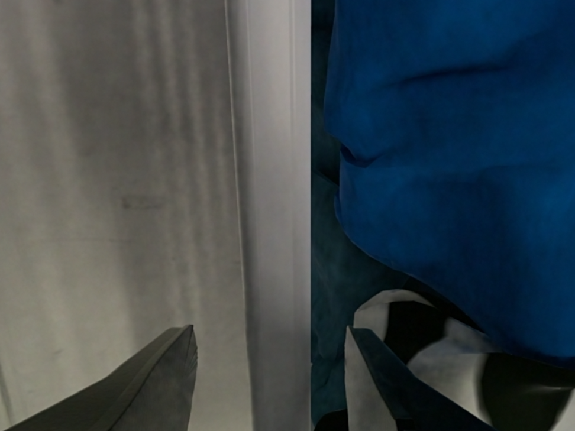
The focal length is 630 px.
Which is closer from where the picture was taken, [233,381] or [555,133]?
[555,133]

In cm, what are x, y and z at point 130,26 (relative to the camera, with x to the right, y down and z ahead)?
(-4.7, -5.6, 18.8)

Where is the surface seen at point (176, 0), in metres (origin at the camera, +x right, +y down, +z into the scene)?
(-0.033, -0.064, 0.188)

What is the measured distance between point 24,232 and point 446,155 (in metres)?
0.149

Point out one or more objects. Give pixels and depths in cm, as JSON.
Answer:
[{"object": "white plastic basket", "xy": [283, 160], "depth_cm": 10.3}]

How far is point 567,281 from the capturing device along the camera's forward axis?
0.115 meters

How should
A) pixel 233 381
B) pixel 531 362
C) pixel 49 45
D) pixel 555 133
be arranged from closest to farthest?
pixel 555 133, pixel 531 362, pixel 49 45, pixel 233 381

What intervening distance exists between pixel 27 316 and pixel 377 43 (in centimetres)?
16.6

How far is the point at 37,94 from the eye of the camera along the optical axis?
18.9cm

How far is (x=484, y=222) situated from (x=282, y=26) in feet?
0.188

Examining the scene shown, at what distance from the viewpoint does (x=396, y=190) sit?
0.131m

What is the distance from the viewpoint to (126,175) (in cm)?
20.9

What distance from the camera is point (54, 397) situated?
0.789ft

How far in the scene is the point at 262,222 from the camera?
0.107 m

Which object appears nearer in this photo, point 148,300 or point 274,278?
point 274,278

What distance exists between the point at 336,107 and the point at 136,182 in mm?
105

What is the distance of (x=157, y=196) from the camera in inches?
8.48

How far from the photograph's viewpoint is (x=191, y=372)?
14.2 cm
